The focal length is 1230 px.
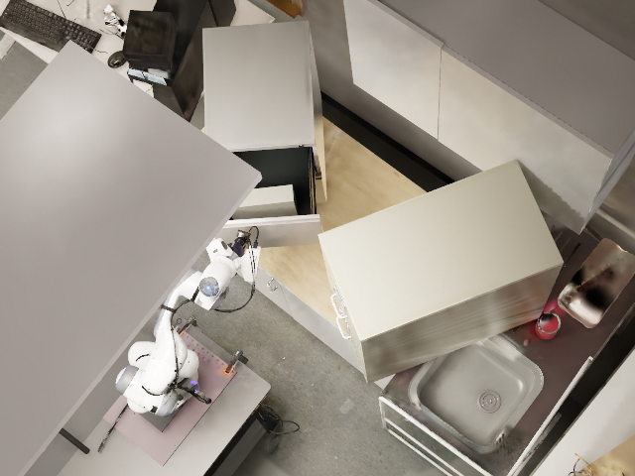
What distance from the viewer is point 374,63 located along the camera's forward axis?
13.755ft

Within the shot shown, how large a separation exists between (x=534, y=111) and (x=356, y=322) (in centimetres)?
87.4

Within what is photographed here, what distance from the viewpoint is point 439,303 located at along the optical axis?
154.66 inches

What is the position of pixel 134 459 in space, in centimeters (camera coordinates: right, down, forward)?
(-70.0, 84.8, 471.2)

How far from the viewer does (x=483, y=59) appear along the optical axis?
368.9 cm

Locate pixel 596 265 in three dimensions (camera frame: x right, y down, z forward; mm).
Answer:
(1043, 102, 4602)

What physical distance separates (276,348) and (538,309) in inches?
59.13

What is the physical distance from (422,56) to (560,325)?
4.171 ft

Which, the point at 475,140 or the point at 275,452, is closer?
the point at 475,140

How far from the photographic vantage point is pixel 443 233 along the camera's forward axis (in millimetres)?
3996

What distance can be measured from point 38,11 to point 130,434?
6.362ft

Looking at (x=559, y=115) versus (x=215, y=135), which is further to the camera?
(x=215, y=135)

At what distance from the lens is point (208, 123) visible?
426.7 centimetres

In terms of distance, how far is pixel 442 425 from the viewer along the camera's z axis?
4.593 meters

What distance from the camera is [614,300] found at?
464.5 cm

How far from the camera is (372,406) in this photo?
5.508m

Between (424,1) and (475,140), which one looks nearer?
(424,1)
